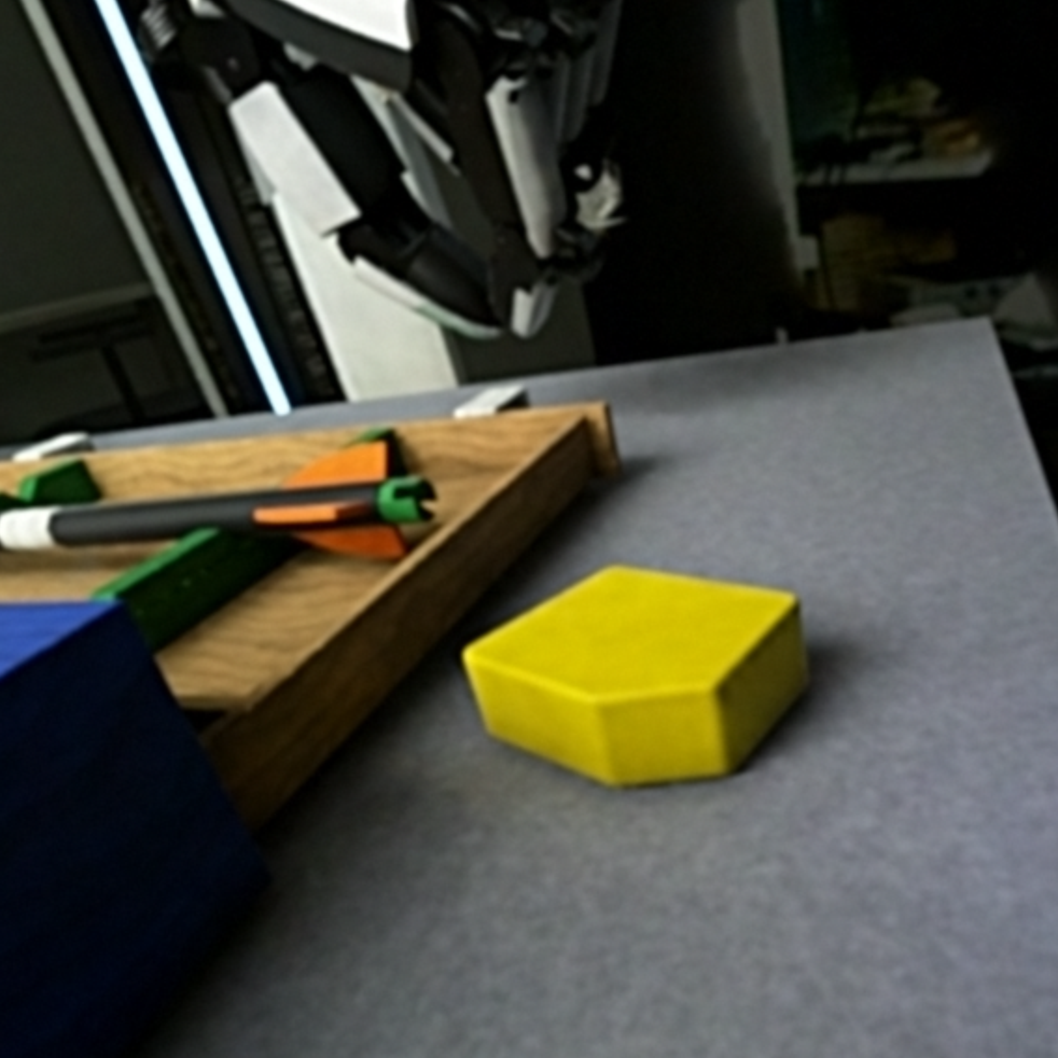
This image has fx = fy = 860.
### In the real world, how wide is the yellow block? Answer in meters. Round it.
0.06 meters

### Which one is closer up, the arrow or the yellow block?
the yellow block

